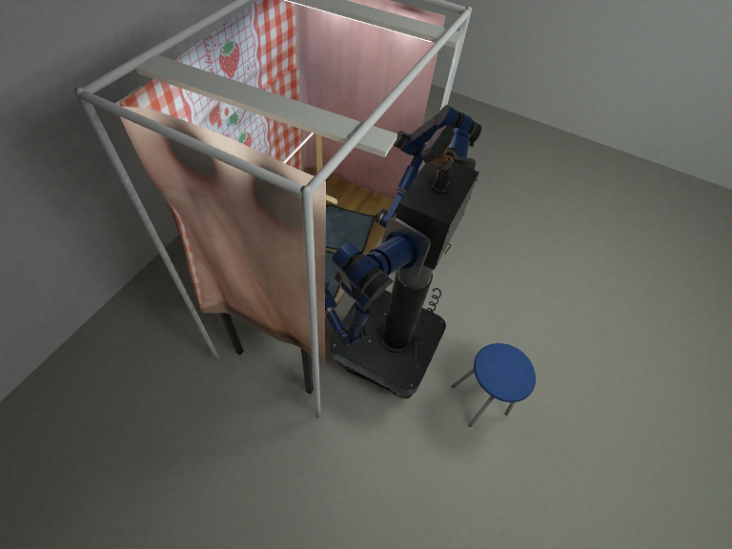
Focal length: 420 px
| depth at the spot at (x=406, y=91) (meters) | 1.90 |
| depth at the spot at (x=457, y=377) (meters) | 2.61 |
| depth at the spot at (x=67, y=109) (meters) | 1.98 |
